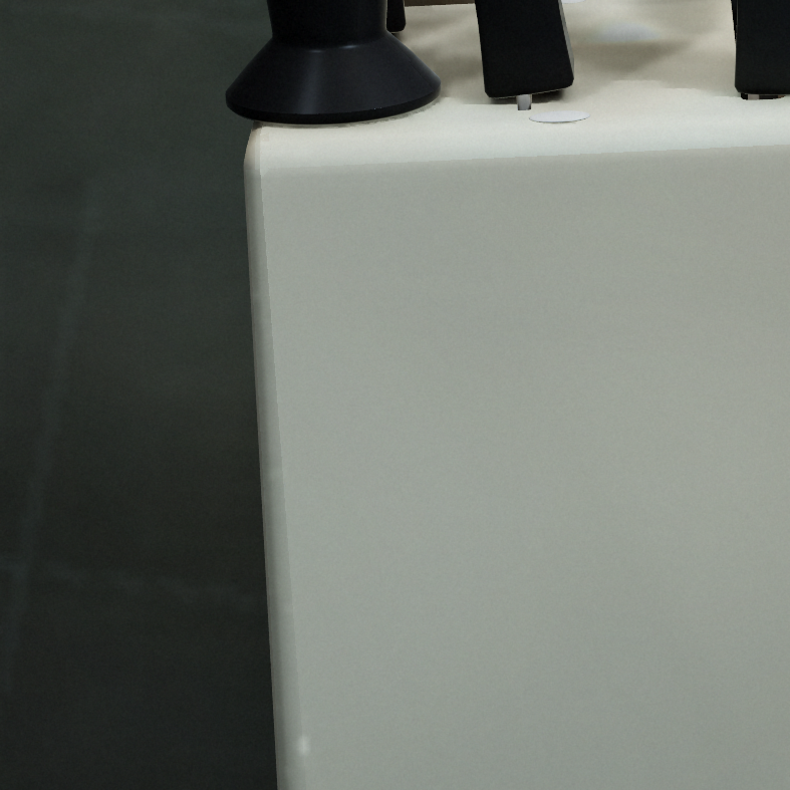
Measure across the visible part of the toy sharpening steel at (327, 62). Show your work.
Real size: about 1.9 cm
Opposite edges: (248, 62), (423, 62)
Size in pixels = 423 - 248 = 175 px
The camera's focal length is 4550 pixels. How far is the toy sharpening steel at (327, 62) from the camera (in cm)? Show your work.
Depth = focal length * real size / size in pixels = 4550 * 1.9 / 175 = 49.4 cm
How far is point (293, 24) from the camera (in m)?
0.501
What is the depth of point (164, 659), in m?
0.622
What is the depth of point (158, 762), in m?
0.611
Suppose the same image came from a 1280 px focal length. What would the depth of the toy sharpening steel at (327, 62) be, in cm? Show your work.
Depth = focal length * real size / size in pixels = 1280 * 1.9 / 175 = 13.9 cm
